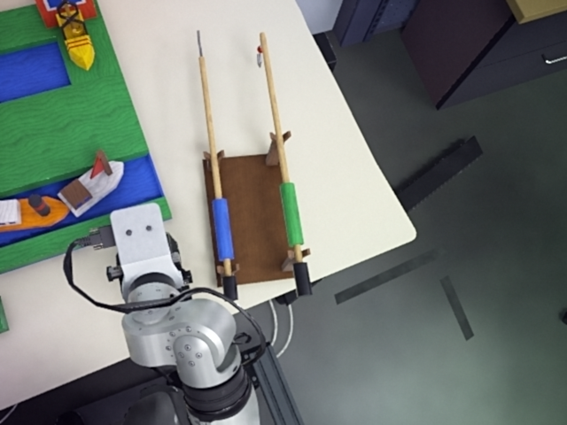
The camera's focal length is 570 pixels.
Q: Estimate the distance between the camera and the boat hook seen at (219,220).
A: 73 cm
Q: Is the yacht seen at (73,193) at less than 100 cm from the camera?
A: Yes
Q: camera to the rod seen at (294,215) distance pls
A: 70 cm
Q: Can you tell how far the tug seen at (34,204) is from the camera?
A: 70 cm
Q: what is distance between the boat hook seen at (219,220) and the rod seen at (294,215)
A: 10 cm
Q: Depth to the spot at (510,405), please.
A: 157 cm
